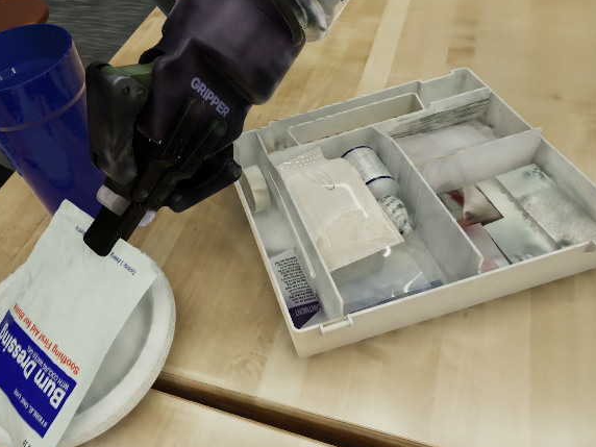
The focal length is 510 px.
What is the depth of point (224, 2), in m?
0.259
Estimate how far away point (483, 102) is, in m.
0.424
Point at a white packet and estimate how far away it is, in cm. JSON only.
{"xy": [44, 388], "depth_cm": 28.5}
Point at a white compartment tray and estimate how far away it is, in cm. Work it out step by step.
Location: (430, 229)
Opposite edges: (258, 248), (562, 154)
Apparent size = √((562 − 258)² + (248 − 154)²) = 318 px
Actual size ≈ 23.2 cm
Depth = focal length × actual size ÷ apparent size = 510 × 23.2 ÷ 318 = 37.2 cm
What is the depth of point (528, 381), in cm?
30.4
